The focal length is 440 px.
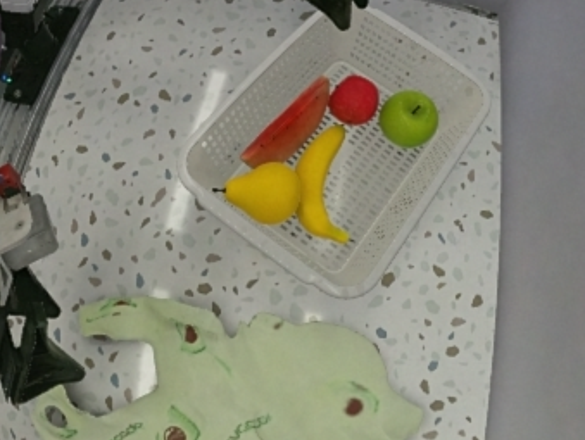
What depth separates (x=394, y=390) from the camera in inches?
20.32

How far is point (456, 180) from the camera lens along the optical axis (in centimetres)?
59.7

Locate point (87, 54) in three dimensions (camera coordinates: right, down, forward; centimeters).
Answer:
(-35.1, -26.3, 65.0)

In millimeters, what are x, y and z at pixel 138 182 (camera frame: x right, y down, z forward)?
(-215, -51, 592)

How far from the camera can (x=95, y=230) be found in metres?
0.573

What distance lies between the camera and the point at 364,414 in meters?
0.506

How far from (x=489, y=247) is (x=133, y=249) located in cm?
48.5

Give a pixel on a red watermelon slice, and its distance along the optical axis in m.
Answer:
[304, 107], 0.544 m

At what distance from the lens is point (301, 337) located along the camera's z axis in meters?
0.533

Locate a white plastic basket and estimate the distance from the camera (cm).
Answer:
(311, 270), 45.4 cm

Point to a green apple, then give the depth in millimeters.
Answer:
[415, 118], 537 millimeters

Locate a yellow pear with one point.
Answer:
(276, 202)

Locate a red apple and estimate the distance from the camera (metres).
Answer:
[347,102], 0.552 metres

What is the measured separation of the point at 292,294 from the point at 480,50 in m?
0.505

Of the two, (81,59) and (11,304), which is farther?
(81,59)

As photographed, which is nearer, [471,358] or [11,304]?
[11,304]

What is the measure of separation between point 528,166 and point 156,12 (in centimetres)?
63.7

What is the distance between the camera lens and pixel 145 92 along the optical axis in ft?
2.067

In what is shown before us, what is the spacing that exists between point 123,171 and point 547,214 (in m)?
0.563

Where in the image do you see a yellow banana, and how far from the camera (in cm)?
[330,140], 56.3 cm

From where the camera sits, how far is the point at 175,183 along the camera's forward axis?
1.941 feet

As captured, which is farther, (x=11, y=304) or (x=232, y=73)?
(x=232, y=73)

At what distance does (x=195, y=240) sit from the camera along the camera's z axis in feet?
1.874
